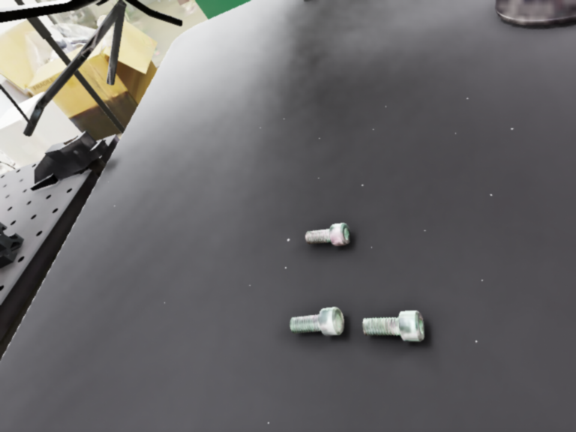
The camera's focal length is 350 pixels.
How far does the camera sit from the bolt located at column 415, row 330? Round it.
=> roughly 14cm
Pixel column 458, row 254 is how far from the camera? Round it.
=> roughly 17cm
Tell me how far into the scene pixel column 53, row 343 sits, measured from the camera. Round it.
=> roughly 23cm
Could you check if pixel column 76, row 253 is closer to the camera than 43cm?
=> yes
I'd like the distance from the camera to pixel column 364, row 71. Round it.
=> roughly 32cm
